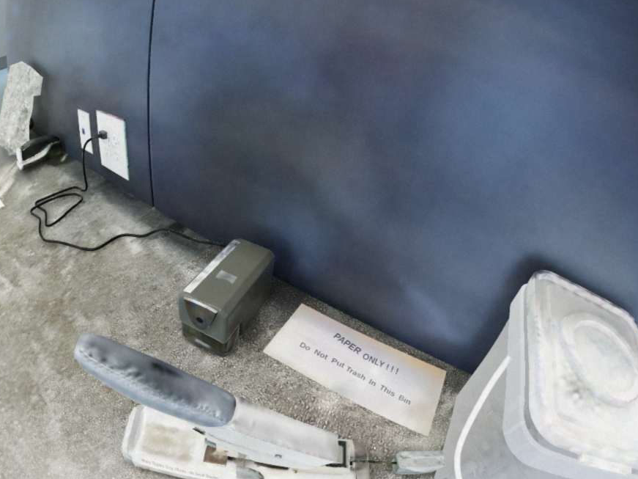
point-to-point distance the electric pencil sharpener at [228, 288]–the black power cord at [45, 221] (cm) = 52.3
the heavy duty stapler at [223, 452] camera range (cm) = 31.1
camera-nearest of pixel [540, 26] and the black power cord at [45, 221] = pixel [540, 26]
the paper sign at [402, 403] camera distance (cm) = 45.4
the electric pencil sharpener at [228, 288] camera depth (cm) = 45.0
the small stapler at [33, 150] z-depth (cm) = 75.1
